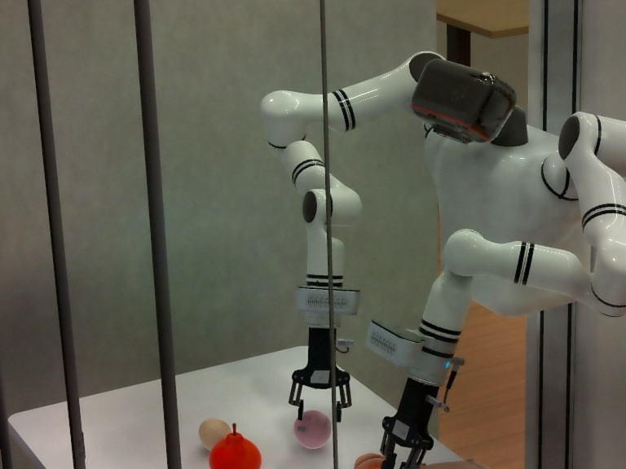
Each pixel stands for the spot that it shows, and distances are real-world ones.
The distance separating point <604, 37> and point <354, 275> is roughly 4 ft.
Comparing the pink fruit located at <320, 428> with point <346, 23>, the object at greater depth is point <346, 23>.
In terms of distance to the camera, between point <604, 37> and point <124, 257> the larger belongs to point <124, 257>.
In camera coordinates, point <308, 0> has a depth of 11 ft.
